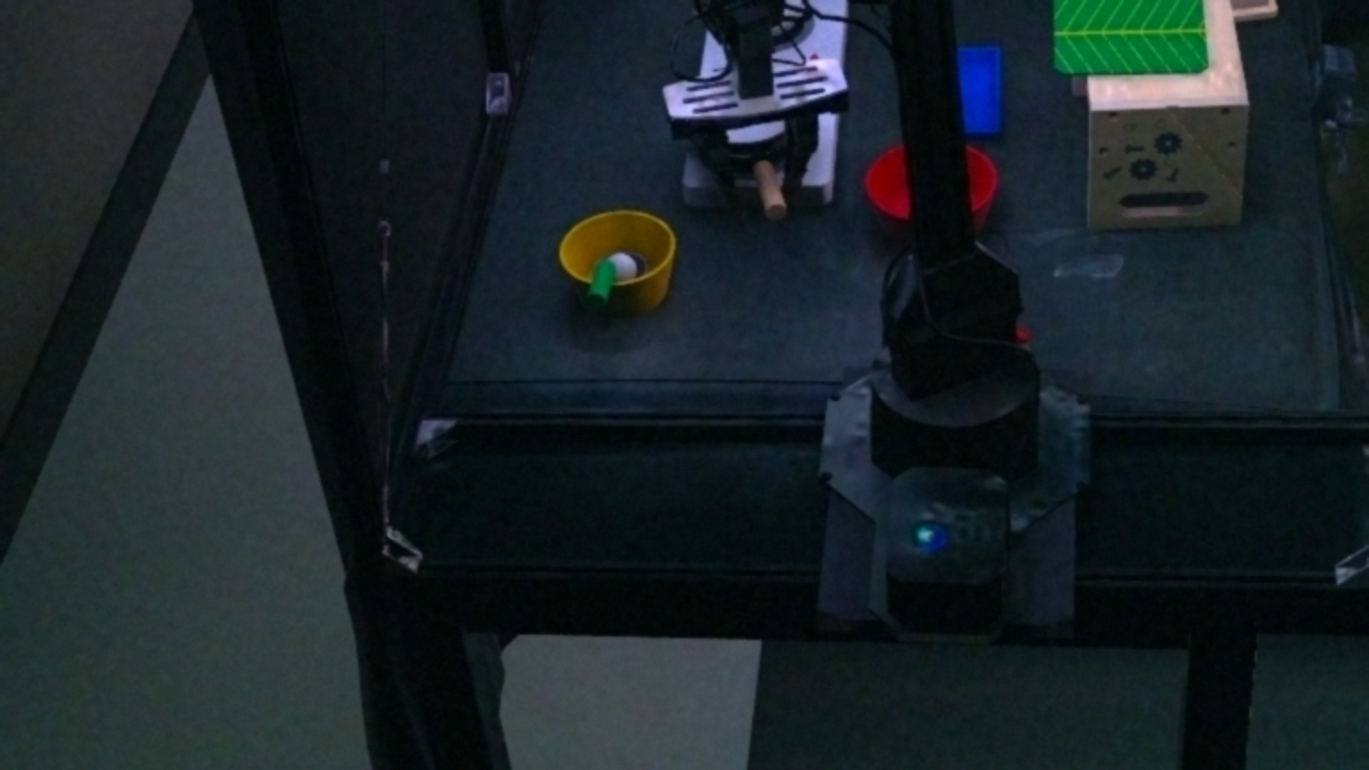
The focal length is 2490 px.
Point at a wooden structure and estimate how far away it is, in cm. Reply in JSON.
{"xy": [1138, 152], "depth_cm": 206.6}
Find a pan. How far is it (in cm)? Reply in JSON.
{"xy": [763, 186], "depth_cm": 210.9}
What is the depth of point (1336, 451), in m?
1.91
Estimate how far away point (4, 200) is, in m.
3.06
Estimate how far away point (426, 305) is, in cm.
210.9
